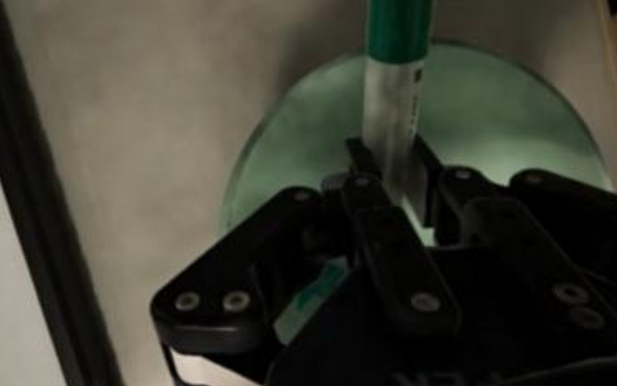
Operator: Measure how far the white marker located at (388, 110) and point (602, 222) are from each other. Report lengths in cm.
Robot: Point (602, 222) lies at a distance from the white marker located at (388, 110) of about 6.8 centimeters.
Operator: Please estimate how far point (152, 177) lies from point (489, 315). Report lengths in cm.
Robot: Straight-line distance, point (152, 177) to point (489, 315): 18.0 centimeters.
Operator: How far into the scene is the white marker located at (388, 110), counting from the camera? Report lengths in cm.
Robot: The white marker located at (388, 110) has a depth from the camera of 14.2 centimeters.
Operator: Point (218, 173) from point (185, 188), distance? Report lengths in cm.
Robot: Measured point to point, point (218, 173) and point (185, 188) are 1.8 centimeters apart.
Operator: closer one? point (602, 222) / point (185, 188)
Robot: Looking at point (602, 222) and point (185, 188), what sits nearer the lens is point (602, 222).
